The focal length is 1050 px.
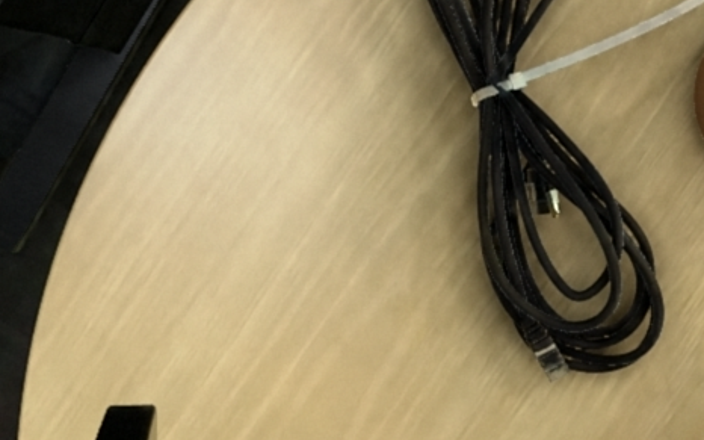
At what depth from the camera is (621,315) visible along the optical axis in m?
0.55

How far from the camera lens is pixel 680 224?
548mm

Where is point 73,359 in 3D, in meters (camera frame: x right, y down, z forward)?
(-0.155, 0.077, 0.571)

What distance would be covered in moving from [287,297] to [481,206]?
0.12 metres

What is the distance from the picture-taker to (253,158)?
1.825 feet

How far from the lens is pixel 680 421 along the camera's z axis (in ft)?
1.82

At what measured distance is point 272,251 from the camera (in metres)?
0.56

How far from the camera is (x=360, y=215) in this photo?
55.6 centimetres

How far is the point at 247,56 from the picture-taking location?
0.55m

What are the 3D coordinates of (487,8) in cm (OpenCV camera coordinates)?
(6.4, -10.1, 50.8)

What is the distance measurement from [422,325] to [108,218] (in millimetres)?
179

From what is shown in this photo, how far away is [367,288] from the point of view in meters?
0.56

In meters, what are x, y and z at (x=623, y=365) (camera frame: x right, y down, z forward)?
(0.139, 0.075, 0.546)

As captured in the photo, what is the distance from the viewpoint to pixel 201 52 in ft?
1.81
